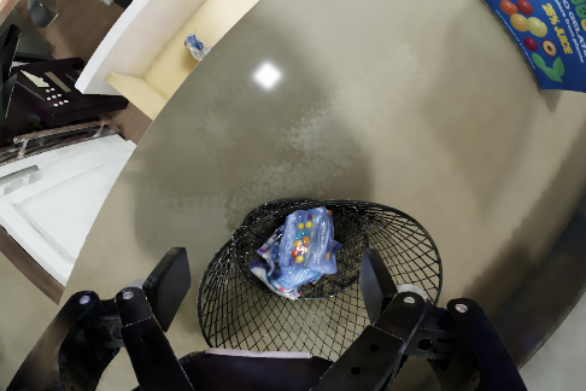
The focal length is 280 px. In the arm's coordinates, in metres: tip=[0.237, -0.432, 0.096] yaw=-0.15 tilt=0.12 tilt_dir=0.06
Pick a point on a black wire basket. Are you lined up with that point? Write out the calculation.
Black wire basket: pixel (306, 204)
Where the gripper would land: (266, 184)
Gap right in the picture ≈ 0.022 m
Gap up in the picture ≈ 0.013 m, ignoring height (the point only appears below the landing spot because of the viewpoint)
Picture right, in the arm's axes = (cos(yaw), sin(yaw)) = (cos(-0.15), sin(-0.15)) = (0.989, -0.149)
Picture up, in the arm's axes = (-sin(yaw), cos(yaw)) = (0.149, 0.989)
Move = gap right × picture right + gap up × picture up = 0.022 × (0.989, -0.149) + 0.013 × (0.149, 0.989) = (0.024, 0.010) m
New position = tip + move = (0.237, -0.432) + (0.024, 0.010) = (0.261, -0.422) m
Length of the move = √(0.024² + 0.010²) = 0.026 m
Lined up (within 0.02 m)? 0.026 ≥ 0.02, so no
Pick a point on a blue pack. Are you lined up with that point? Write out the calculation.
Blue pack: pixel (305, 245)
Where the gripper would land: (266, 184)
Gap right in the picture ≈ 0.034 m
Gap up in the picture ≈ -0.053 m
Picture right, in the arm's axes = (cos(yaw), sin(yaw)) = (cos(-0.15), sin(-0.15)) = (0.989, -0.149)
Picture up, in the arm's axes = (-sin(yaw), cos(yaw)) = (0.149, 0.989)
Move = gap right × picture right + gap up × picture up = 0.034 × (0.989, -0.149) + (-0.053) × (0.149, 0.989) = (0.026, -0.057) m
New position = tip + move = (0.237, -0.432) + (0.026, -0.057) = (0.263, -0.489) m
Length of the move = √(0.026² + (-0.057)²) = 0.063 m
Lined up (within 0.02 m)? 0.063 ≥ 0.02, so no
